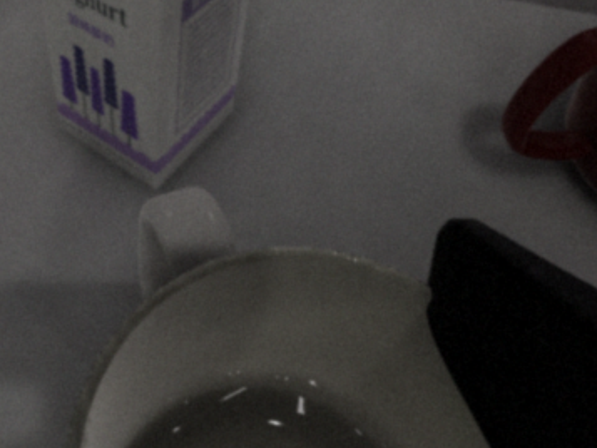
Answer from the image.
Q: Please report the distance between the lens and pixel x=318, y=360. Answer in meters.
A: 0.175 m
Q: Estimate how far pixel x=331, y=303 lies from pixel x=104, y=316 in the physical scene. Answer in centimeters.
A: 9.5 cm
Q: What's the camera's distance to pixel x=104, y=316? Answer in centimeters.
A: 21.2 cm
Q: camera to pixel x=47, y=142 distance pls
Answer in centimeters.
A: 24.7 cm
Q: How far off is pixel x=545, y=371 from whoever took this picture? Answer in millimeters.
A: 101 mm
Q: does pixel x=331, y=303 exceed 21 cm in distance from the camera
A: no
